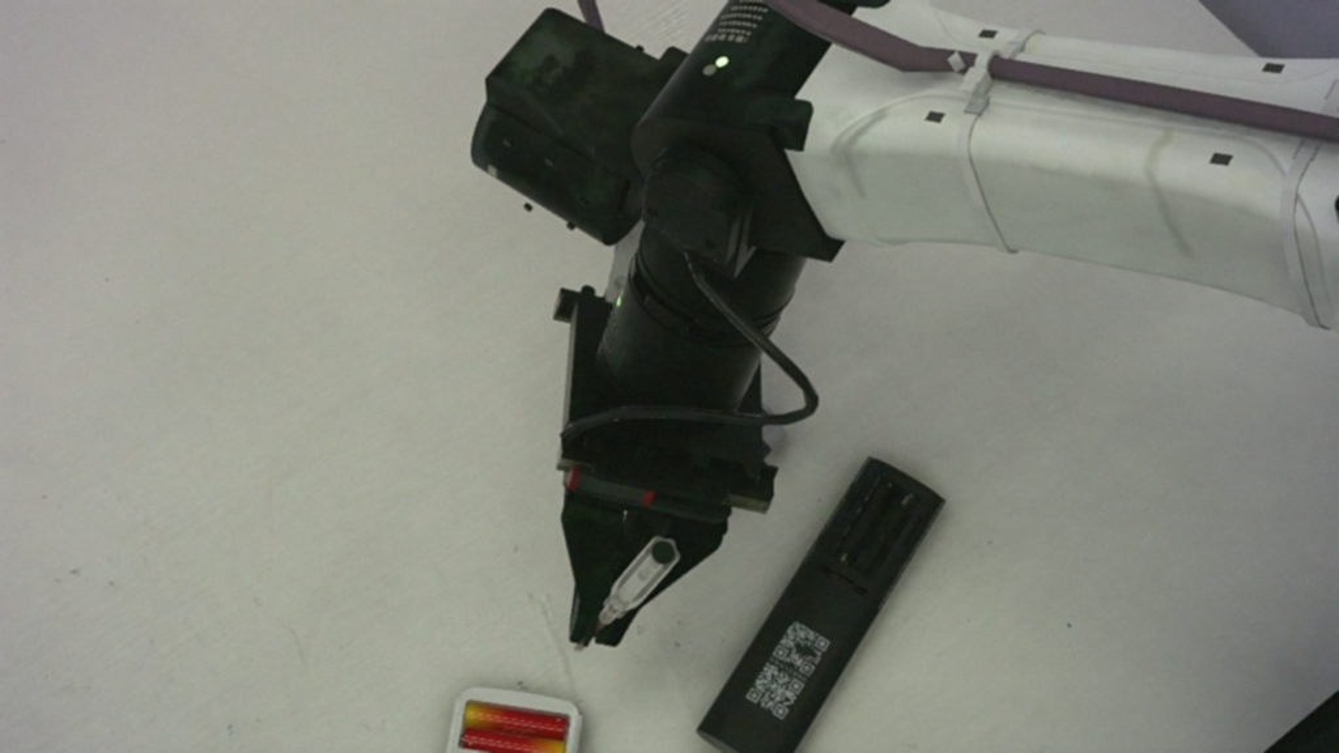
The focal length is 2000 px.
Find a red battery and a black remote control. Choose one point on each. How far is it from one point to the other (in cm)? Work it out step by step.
Red battery: pixel (481, 713), depth ~ 84.0 cm
Black remote control: pixel (799, 668), depth ~ 85.5 cm
Difference across the image ~ 13.6 cm
Depth difference = 85.5 - 84.0 = 1.5 cm
Straight-line distance = sqrt(difference across the image**2 + depth difference**2) = sqrt(13.6**2 + 1.5**2) = 13.7 cm
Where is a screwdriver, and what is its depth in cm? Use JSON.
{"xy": [636, 592], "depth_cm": 71.6}
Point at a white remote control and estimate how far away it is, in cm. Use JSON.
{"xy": [522, 701], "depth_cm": 84.4}
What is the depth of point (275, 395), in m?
0.916
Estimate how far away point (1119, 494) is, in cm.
91.3
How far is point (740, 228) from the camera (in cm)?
61.9
